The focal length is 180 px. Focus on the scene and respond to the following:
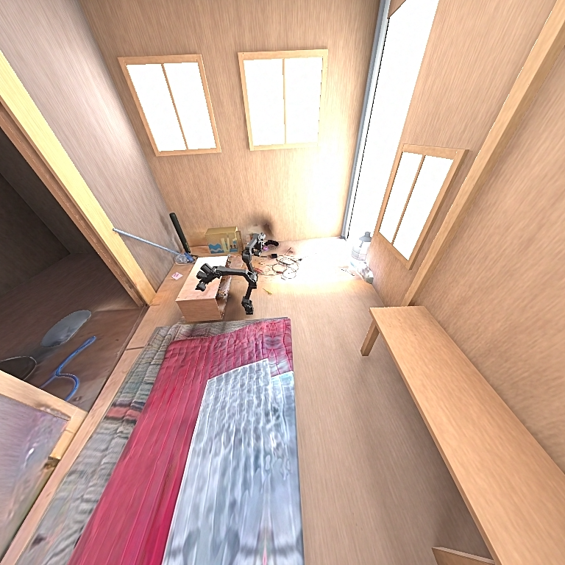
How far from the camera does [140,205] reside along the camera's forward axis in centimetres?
182.9

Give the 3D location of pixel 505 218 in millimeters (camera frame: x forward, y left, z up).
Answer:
(739, -890, 257)

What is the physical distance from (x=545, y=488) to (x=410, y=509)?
1.650 feet

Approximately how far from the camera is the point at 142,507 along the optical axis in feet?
2.618

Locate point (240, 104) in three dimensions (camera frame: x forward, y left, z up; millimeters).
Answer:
(1805, 406, 1735)

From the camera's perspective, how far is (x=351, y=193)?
2.353 metres

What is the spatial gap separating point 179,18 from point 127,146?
1.069 meters

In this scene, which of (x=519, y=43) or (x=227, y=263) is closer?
(x=519, y=43)

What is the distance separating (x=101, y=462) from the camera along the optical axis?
3.088 ft

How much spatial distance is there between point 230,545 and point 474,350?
132.9 cm

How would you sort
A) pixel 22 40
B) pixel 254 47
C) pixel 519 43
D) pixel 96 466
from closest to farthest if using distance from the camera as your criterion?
1. pixel 519 43
2. pixel 96 466
3. pixel 22 40
4. pixel 254 47

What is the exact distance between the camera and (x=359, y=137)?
2.010m

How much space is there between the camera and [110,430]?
104.1 centimetres

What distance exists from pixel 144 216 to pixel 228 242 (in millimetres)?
902

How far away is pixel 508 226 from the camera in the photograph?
728 millimetres

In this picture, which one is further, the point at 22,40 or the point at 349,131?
the point at 349,131

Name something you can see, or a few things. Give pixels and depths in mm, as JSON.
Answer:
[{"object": "striped woven rug", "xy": [107, 441], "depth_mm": 1007}, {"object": "water jug", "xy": [362, 244], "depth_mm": 1966}, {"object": "taped cardboard box", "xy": [226, 238], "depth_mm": 2414}]

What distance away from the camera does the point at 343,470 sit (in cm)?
90.3
